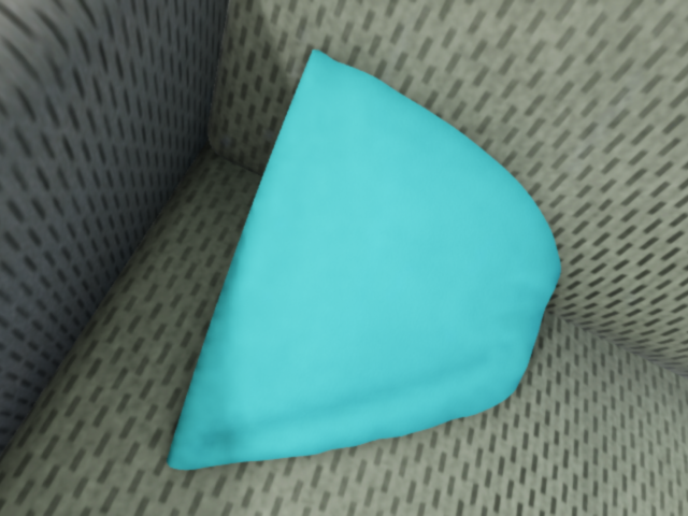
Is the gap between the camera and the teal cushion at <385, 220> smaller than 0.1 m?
No

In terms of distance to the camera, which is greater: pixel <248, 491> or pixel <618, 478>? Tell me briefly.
Pixel <618, 478>, I'd say.

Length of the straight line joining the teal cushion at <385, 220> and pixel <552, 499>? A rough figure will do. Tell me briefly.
Approximately 0.24 m.

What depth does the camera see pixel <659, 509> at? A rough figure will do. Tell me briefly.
Around 0.35 m.

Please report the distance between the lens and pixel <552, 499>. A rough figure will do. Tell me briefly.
Somewhere near 0.33 m.

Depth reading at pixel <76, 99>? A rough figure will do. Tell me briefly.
0.21 m, roughly.

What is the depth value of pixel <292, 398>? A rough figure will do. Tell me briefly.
I'd say 0.27 m.

